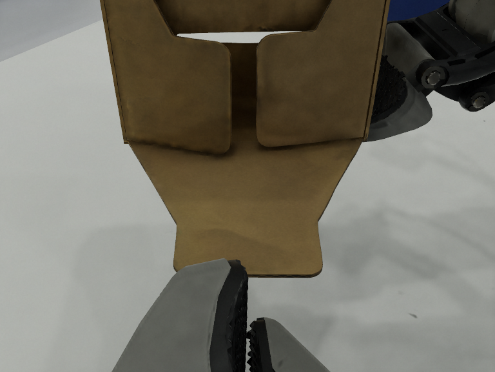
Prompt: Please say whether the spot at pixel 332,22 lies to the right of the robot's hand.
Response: Yes.

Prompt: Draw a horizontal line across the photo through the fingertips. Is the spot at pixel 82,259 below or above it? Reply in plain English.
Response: The spot at pixel 82,259 appears above the fingertips in the photo.

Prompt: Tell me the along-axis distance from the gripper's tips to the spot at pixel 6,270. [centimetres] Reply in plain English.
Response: Measured along the approach axis, the fingertips are short of the spot at pixel 6,270 by 13.5 cm.

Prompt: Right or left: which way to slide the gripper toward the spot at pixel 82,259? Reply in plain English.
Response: For alignment with the spot at pixel 82,259, the direction of travel is left.

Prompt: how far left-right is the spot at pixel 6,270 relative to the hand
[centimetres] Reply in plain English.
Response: The left/right displacement of the spot at pixel 6,270 relative to the tool tip is 13.9 cm to the left.

